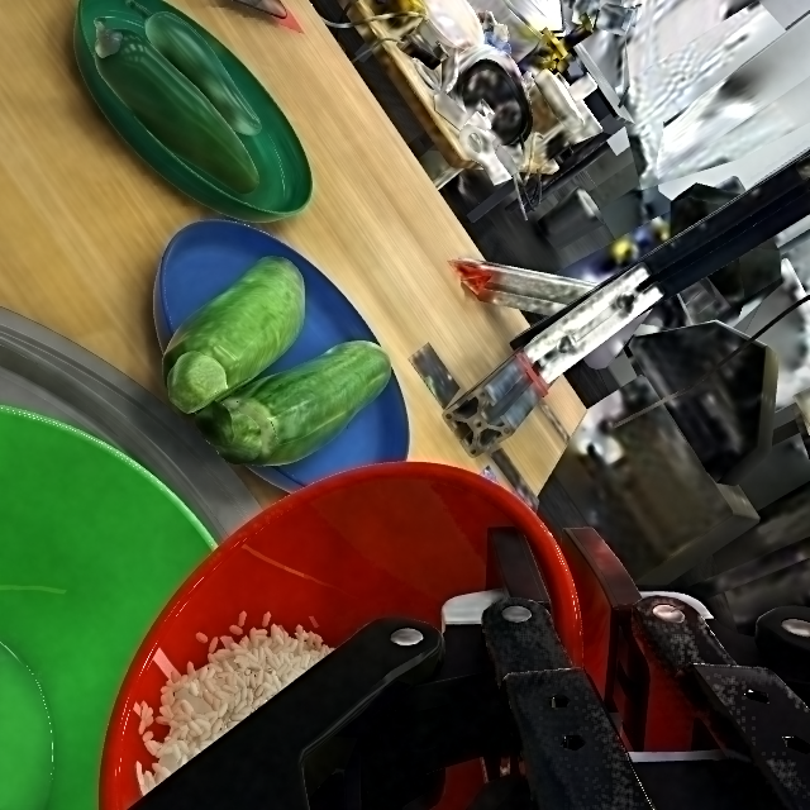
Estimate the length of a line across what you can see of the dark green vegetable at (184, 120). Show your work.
Actual span: about 13.4 cm
Opposite edges: (96, 32), (254, 190)
Span in the image = sqrt((254 - 96)^2 + (190 - 32)^2) = 223 px
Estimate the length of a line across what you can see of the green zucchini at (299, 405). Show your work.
Actual span: about 4.1 cm
Opposite edges: (283, 371), (319, 449)
Span in the image = sqrt((319 - 283)^2 + (449 - 371)^2) = 86 px
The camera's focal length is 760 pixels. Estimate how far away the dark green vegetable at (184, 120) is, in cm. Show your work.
Distance from the camera = focal length * actual span / span in the image = 760 * 13.4 / 223 = 45.7 cm
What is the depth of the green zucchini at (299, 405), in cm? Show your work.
Distance from the camera = focal length * actual span / span in the image = 760 * 4.1 / 86 = 36.2 cm
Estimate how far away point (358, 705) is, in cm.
10.2
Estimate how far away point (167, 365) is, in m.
0.310
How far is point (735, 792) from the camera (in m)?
0.088
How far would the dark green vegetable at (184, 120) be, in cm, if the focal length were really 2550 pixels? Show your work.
Distance from the camera = focal length * actual span / span in the image = 2550 * 13.4 / 223 = 153.2 cm
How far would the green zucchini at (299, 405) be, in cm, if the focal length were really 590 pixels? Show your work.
Distance from the camera = focal length * actual span / span in the image = 590 * 4.1 / 86 = 28.1 cm
